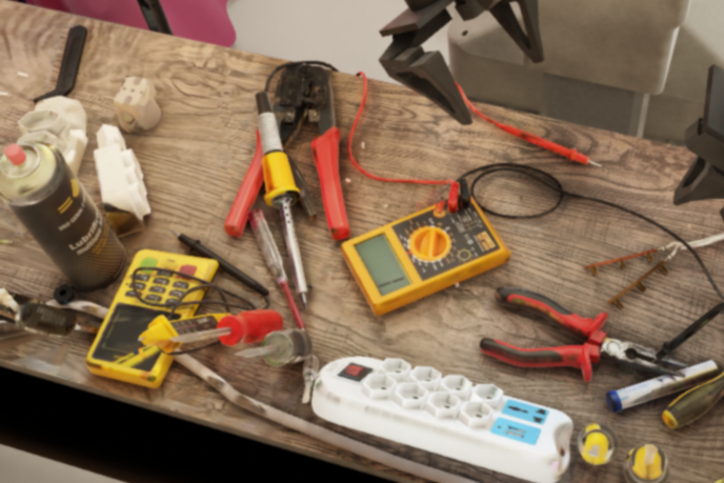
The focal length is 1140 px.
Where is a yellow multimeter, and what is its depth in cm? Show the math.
Position in the image: (425, 268)
Edges: (359, 287), (487, 218)
Span in the image = √((487 − 359)² + (287 − 218)²) = 145 px
True span ≈ 12.7 cm
Depth = focal length × true span / span in the image = 1140 × 12.7 / 145 = 99.8 cm
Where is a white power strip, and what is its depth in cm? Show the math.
Position in the image: (539, 442)
Edges: (316, 375), (570, 450)
Span in the image = √((570 − 316)² + (450 − 375)²) = 265 px
True span ≈ 19.9 cm
Depth = focal length × true span / span in the image = 1140 × 19.9 / 265 = 85.6 cm
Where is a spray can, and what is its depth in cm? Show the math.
Position in the image: (28, 193)
Edges: (30, 235), (89, 196)
Span in the image = √((89 − 30)² + (235 − 196)²) = 71 px
True span ≈ 5.6 cm
Depth = focal length × true span / span in the image = 1140 × 5.6 / 71 = 89.9 cm
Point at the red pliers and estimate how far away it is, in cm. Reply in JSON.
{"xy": [617, 350], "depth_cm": 91.8}
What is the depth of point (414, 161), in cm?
105.5
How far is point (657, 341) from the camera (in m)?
0.941
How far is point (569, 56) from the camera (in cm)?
128.6
